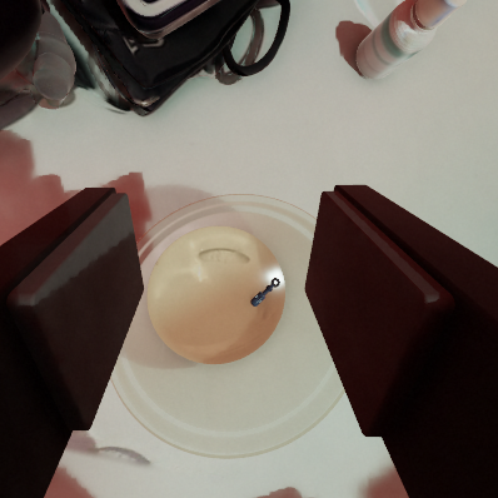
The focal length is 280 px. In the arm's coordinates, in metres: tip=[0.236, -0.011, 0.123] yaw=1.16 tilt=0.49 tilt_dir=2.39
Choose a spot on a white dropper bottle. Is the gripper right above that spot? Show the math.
White dropper bottle: pixel (394, 45)
Where the gripper would land: (190, 236)
Gap right in the image ≈ 0.126 m
Gap up in the image ≈ 0.117 m
Image right, in the arm's axes = (cos(yaw), sin(yaw)) = (cos(1.16), sin(1.16)) = (0.399, 0.917)
Image up, in the arm's axes = (-sin(yaw), cos(yaw)) = (-0.917, 0.399)
Move = gap right × image right + gap up × image up = 0.126 × (0.399, 0.917) + 0.117 × (-0.917, 0.399) = (-0.057, 0.162) m
Target = tip + move = (0.236, -0.011) + (-0.057, 0.162) = (0.179, 0.151) m
Distance to move = √((-0.057)² + 0.162²) = 0.172 m
Lined up (within 0.02 m)? 0.172 ≥ 0.02, so no
